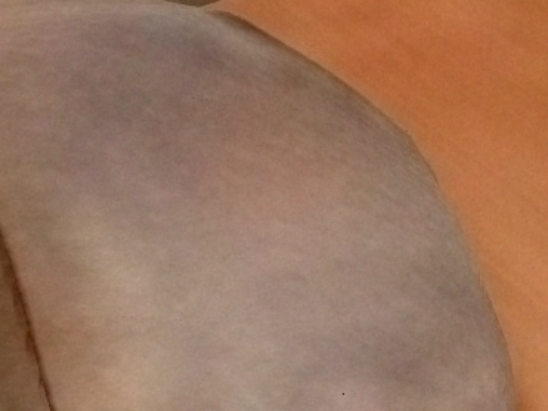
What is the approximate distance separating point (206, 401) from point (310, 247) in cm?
2.5

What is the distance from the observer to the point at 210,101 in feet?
0.553

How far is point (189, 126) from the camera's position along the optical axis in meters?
0.165

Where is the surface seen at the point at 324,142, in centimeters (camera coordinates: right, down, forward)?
(0.7, -0.9, 16.8)

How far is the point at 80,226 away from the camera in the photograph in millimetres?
152

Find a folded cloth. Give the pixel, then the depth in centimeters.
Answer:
(177, 300), 14.9 centimeters

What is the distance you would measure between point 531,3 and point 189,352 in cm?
14.1

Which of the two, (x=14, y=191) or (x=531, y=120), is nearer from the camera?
(x=14, y=191)

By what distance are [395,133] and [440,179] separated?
0.024 metres

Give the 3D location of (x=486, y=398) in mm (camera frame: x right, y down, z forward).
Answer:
(26, 24, 148)

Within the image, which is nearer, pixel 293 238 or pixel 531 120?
pixel 293 238

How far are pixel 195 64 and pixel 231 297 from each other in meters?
0.041

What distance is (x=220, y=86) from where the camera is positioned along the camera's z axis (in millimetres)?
171

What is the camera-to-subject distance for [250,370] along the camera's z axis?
144mm

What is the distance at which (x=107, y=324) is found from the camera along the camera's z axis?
146 mm

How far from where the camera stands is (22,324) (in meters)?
0.149

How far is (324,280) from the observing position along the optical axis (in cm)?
15.1

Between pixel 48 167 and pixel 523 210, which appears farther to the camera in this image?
pixel 523 210
